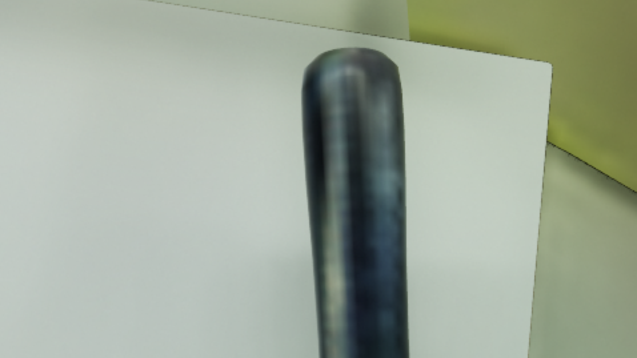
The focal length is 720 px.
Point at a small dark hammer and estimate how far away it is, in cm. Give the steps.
Position in the image: (348, 306)
Edge pixels: (309, 225), (406, 222)
Size in pixels = √((406 - 309)² + (225 - 222)²) = 97 px
True size ≈ 1.4 cm
Distance from the camera = focal length · true size / size in pixels = 720 · 1.4 / 97 = 10.4 cm
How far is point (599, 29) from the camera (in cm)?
16.6
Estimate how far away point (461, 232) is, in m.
0.15
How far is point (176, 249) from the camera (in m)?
0.15
